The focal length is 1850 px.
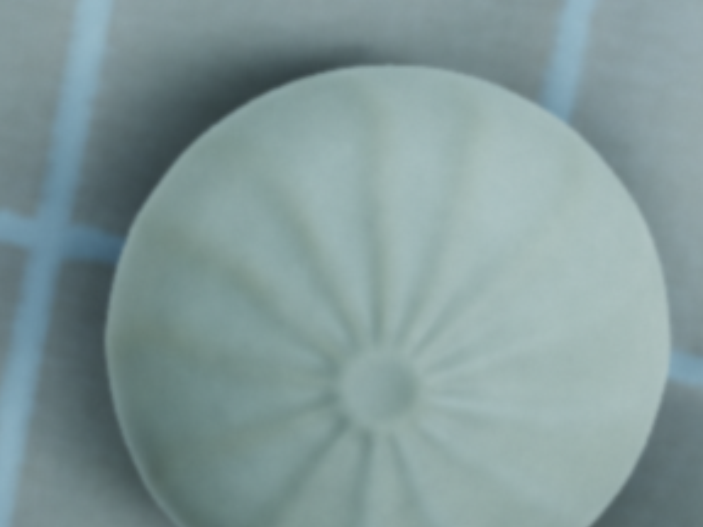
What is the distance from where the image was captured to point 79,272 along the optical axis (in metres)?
0.190

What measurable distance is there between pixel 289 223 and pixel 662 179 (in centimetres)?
5.0

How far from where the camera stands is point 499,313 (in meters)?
0.152

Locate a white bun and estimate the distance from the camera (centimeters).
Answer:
(350, 430), 15.0 centimeters

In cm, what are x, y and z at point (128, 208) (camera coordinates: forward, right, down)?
(18.9, -2.3, -0.6)

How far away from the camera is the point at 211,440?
156 mm

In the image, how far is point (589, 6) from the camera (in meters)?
0.186

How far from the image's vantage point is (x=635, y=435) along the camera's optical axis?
6.46 inches

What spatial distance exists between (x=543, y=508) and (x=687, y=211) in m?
0.043

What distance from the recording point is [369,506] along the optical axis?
0.153 m

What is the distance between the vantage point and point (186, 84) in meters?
0.188

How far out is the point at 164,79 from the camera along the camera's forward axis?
18.8 centimetres

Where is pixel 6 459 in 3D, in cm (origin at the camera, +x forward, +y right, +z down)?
(19.1, -3.5, 2.0)
